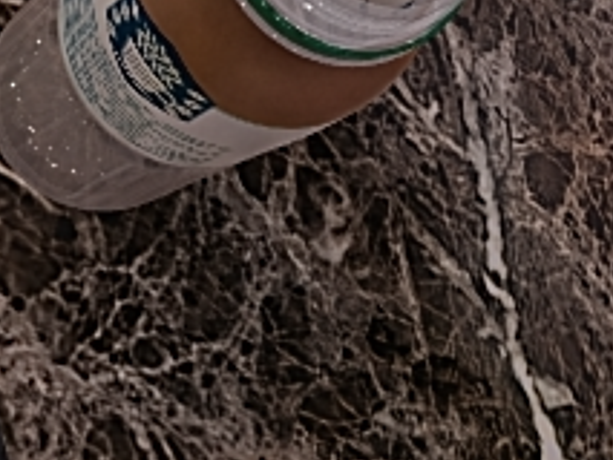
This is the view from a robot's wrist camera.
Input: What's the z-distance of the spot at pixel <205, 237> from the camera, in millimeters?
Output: 379 millimeters
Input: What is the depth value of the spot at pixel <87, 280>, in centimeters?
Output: 36.6 centimeters
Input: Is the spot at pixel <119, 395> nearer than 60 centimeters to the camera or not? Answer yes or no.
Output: yes
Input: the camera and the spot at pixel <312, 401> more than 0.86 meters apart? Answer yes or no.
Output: no
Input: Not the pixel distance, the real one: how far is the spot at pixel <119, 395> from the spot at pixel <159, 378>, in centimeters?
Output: 1.1 centimeters
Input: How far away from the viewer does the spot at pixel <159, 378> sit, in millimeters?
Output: 370 millimeters
